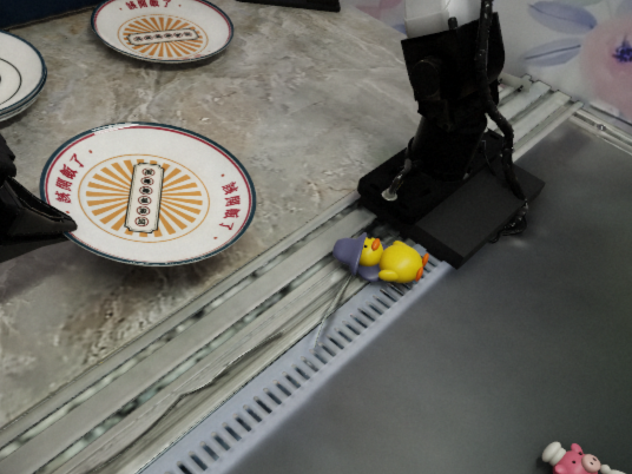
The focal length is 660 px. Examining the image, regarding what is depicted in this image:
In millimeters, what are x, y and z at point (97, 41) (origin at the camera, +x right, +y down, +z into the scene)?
(-272, -243, 808)

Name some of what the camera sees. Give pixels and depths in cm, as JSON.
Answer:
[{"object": "white plate", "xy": [157, 189], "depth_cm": 56.4}]

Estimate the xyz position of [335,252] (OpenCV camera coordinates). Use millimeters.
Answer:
(17, 15, 603)

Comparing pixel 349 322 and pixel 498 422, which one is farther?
pixel 349 322

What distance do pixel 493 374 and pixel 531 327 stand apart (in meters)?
0.07

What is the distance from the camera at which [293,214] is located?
2.143ft

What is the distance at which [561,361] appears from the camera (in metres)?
0.58

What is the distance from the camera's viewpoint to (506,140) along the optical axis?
0.70m

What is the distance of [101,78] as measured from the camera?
29.73 inches

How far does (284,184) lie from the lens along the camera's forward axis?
0.68m

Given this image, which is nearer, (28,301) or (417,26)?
(28,301)

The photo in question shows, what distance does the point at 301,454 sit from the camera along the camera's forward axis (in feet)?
1.55

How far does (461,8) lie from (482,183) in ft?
0.62

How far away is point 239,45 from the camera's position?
0.86 meters

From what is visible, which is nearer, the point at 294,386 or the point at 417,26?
the point at 294,386

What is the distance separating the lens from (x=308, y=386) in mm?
516

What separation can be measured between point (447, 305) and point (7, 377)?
37.3 cm

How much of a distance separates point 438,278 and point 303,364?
169 mm
